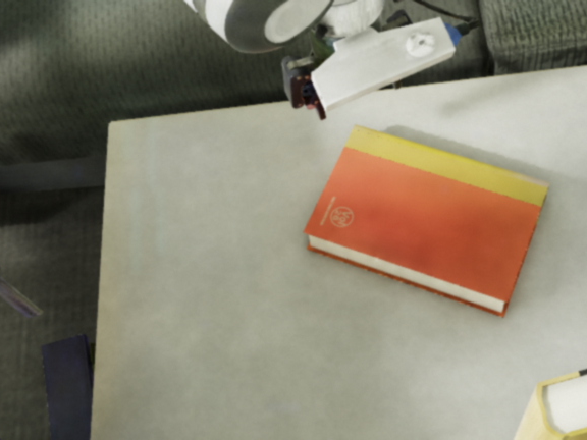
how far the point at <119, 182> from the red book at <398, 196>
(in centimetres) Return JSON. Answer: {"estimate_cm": 36.1}
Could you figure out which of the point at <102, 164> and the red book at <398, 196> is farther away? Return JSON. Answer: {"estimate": "point at <102, 164>"}
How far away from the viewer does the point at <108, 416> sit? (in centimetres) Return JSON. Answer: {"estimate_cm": 96.3}
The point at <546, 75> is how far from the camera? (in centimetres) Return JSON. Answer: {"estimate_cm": 109.4}
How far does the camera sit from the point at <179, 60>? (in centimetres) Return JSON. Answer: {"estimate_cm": 122.6}
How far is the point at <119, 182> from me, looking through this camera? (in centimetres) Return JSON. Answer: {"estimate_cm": 110.5}
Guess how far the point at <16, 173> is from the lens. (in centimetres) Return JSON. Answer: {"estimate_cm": 151.3}
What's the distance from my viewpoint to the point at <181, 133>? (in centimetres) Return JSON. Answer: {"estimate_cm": 112.8}
